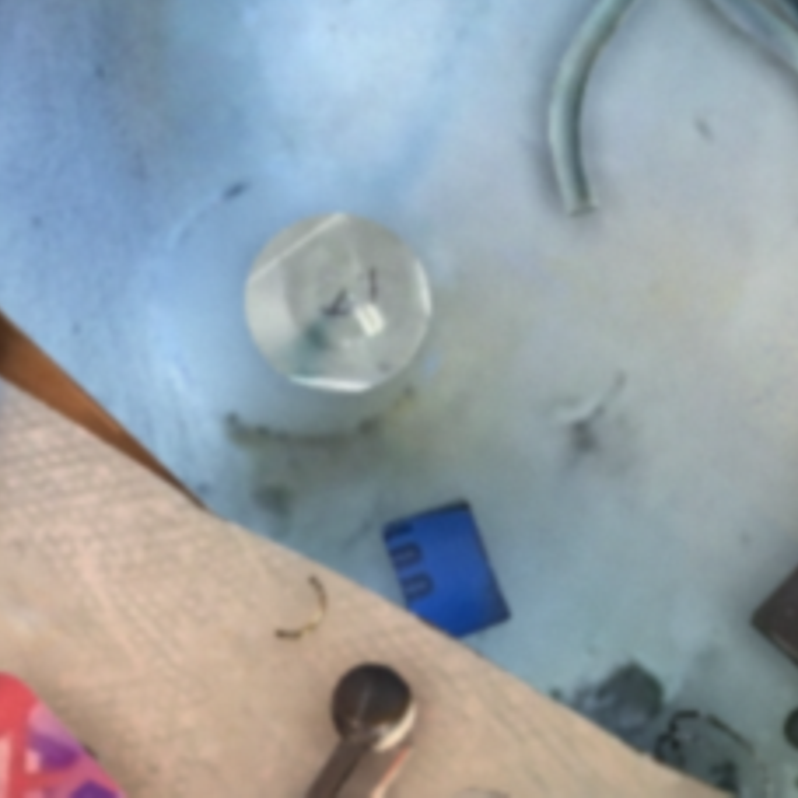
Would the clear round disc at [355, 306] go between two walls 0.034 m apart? no
